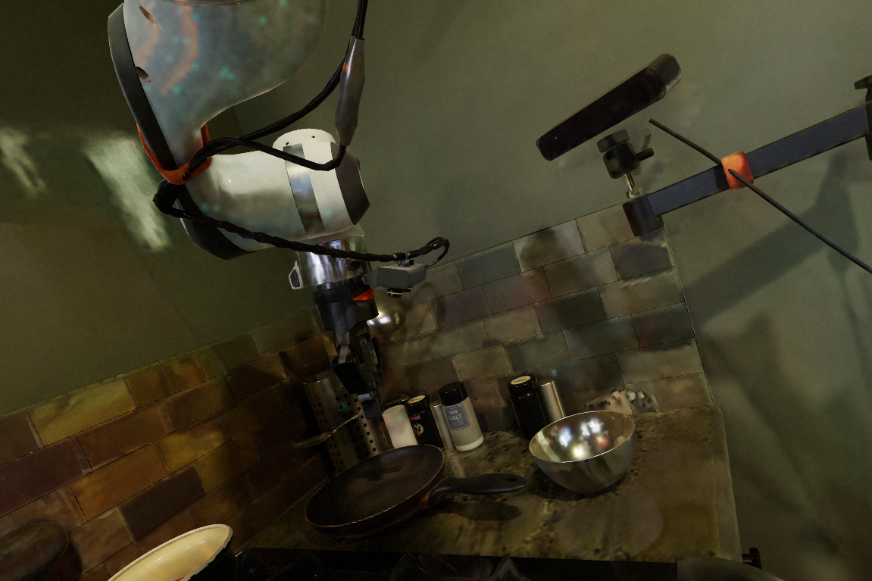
the small steel bowl located at (x=567, y=454) est. width (centimetres) = 11
true distance the dark frying pan located at (x=356, y=504) to the small steel bowl located at (x=567, y=454) (centimetres) = 31
